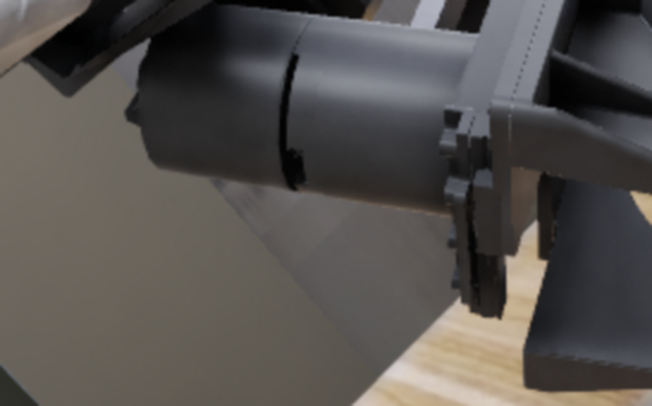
(1) Is the surface at (x=189, y=385) more remote from the camera than the surface at (x=357, y=130)?
(A) Yes (B) No
Solution: (A)
(2) the depth at the surface at (x=533, y=349)?
(A) 65 cm (B) 41 cm (C) 102 cm (D) 161 cm
Solution: (B)
(3) Can you estimate how far the surface at (x=543, y=118) is from the surface at (x=357, y=130)?
(A) 3 cm (B) 8 cm (C) 5 cm
Solution: (B)
